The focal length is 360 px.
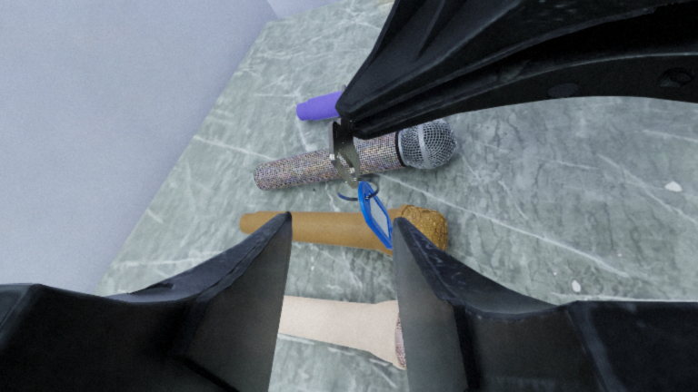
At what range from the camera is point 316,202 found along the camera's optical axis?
417mm

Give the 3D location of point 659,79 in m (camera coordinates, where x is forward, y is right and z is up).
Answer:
(0.115, 0.099, 0.037)

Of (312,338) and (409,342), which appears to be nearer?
(409,342)

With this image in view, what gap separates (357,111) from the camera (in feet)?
0.465

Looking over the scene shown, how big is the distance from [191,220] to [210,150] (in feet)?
0.452

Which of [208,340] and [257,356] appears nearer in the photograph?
[208,340]

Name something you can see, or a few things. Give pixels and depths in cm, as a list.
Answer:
- metal keyring attachment (345,147): 14.4 cm

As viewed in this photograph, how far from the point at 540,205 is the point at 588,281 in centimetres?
7.1

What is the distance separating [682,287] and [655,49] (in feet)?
0.671

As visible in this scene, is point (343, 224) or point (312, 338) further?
point (343, 224)

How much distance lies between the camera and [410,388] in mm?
117

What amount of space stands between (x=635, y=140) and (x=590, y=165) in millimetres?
41

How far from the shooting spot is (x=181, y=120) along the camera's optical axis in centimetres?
62.1

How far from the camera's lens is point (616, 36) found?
0.391ft

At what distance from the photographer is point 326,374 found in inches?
11.83

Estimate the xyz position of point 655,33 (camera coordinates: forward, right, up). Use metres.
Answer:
(0.113, 0.096, 0.051)

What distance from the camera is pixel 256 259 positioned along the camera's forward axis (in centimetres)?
9.9

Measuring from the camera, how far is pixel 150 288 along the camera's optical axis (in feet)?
0.256
